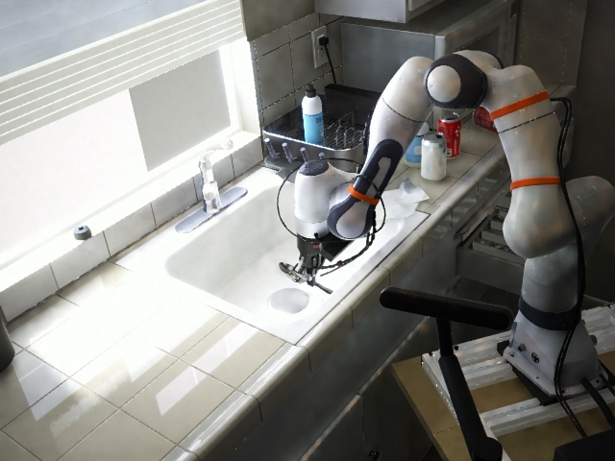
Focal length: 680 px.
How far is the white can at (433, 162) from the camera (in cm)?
180.4
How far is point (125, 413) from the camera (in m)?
1.243
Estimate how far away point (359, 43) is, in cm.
211.6
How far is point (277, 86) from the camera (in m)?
2.008
